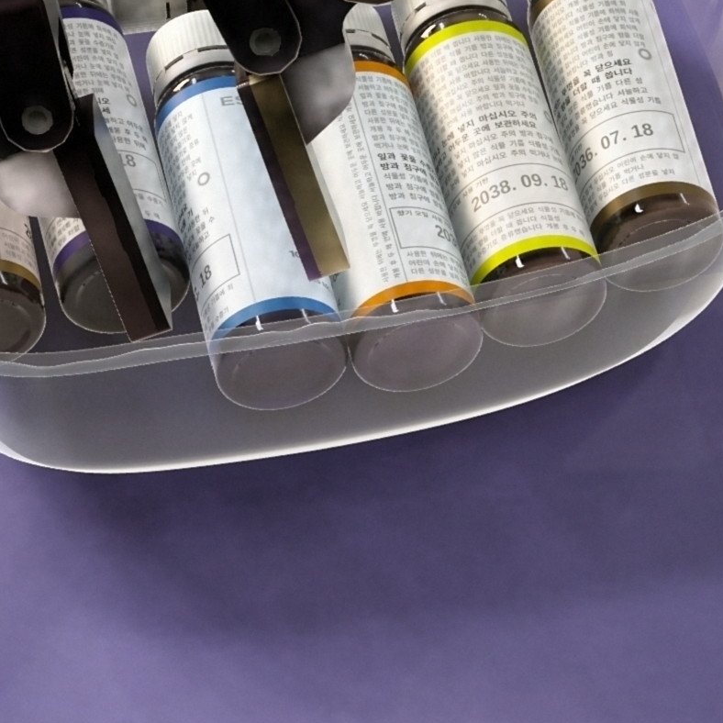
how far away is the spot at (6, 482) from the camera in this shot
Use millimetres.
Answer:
About 617 mm
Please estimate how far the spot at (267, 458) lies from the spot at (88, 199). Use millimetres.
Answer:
About 64 mm
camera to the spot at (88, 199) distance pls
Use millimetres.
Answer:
About 584 mm
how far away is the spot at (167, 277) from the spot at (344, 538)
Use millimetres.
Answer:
About 55 mm
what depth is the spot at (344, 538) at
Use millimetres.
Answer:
About 611 mm
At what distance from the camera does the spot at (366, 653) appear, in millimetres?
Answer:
About 597 mm
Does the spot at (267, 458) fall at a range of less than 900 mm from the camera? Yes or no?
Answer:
Yes
